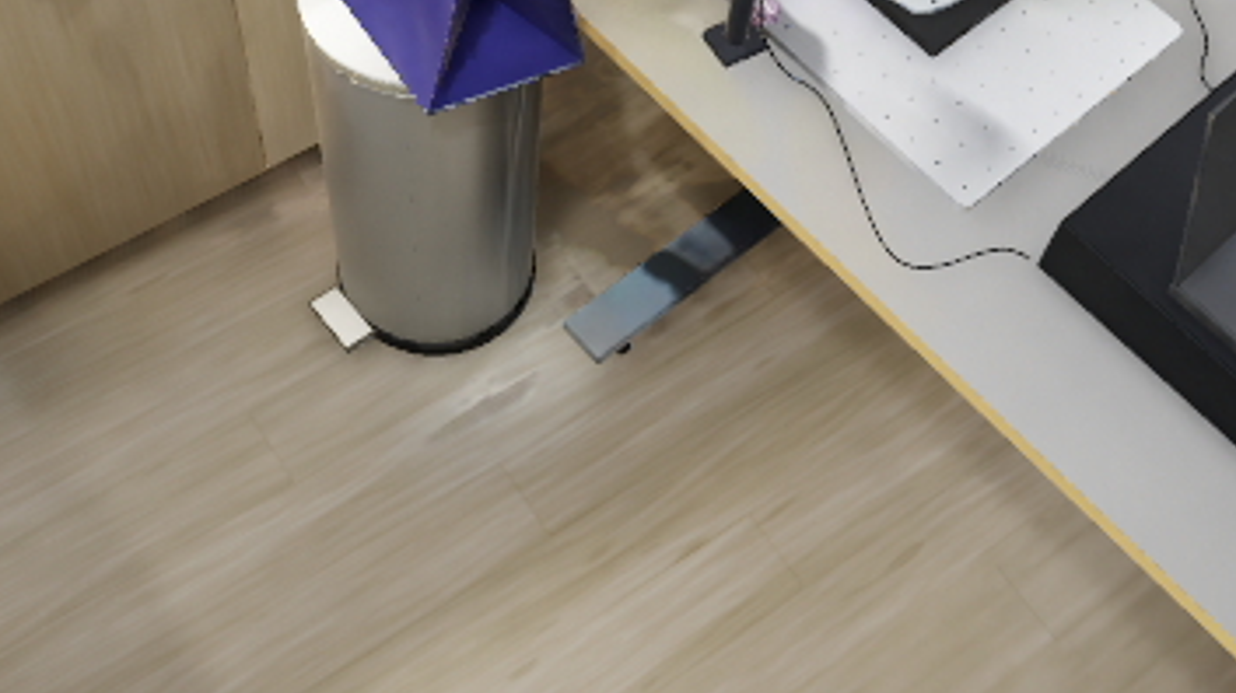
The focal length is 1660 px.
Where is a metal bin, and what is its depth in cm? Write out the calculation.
Location: (400, 243)
Opposite edges: (323, 157), (539, 157)
Apparent size = 539 − 323 = 216 px
Physical size ≈ 26.9 cm
Distance = focal length × physical size ÷ apparent size = 1660 × 26.9 ÷ 216 = 206.7 cm
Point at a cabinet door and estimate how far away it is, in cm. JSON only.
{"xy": [127, 131], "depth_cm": 212.8}
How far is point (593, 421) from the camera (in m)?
2.364
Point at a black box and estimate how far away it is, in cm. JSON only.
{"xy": [1129, 267], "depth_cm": 161.6}
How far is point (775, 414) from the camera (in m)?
2.411
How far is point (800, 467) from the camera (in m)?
2.371
